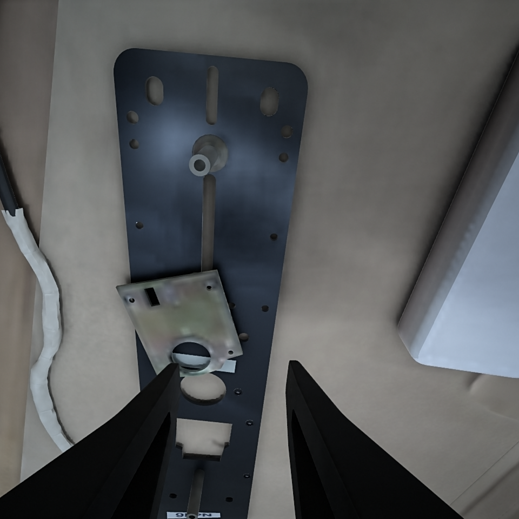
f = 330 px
L/R of the black metal back plate near (175,215) w.r.t. gripper: left
fingertip distance (the white wrapped cable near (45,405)): 15.7 centimetres
the metal plate near (183,323) sideways correction: 2.8 centimetres to the left
left-right and up-down from the gripper axis to the spot at pixel (273,59): 1.4 centimetres to the right and 9.8 centimetres up
the black metal back plate near (175,215) vertical alignment error from the tool axis, hand camera: 3.7 centimetres up
